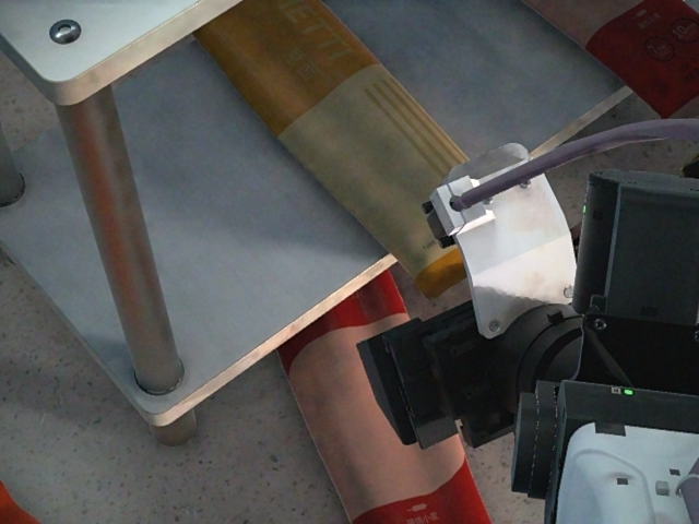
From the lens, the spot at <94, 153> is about 62.9 cm away.
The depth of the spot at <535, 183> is 70.0 cm.
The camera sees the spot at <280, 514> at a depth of 84.8 cm.
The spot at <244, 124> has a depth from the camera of 91.1 cm.
